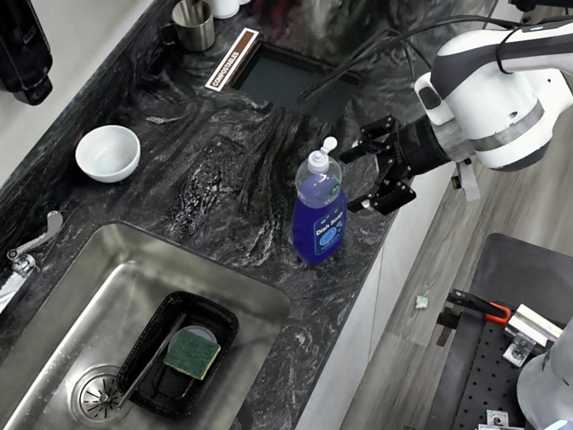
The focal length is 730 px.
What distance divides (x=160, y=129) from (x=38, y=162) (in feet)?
0.81

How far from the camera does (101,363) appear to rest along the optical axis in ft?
4.44

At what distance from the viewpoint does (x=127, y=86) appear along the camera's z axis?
4.867 ft

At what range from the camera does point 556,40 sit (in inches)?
29.43

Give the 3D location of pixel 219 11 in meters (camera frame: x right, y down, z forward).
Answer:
(-0.143, -0.437, 1.576)

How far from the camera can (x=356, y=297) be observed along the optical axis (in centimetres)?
125.6

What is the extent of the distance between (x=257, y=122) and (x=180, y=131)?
15.2 centimetres

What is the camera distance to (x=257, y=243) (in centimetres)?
130.0

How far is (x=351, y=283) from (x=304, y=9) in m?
0.67

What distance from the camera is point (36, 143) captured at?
1.31m

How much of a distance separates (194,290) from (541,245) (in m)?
1.28

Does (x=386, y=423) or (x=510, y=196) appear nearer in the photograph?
(x=386, y=423)

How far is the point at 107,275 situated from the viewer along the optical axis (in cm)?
142.8

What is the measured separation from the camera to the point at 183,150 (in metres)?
1.42

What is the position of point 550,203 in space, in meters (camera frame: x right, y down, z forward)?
(0.848, -0.037, 2.331)

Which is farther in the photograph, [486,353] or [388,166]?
[486,353]

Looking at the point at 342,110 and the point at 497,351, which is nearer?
the point at 497,351
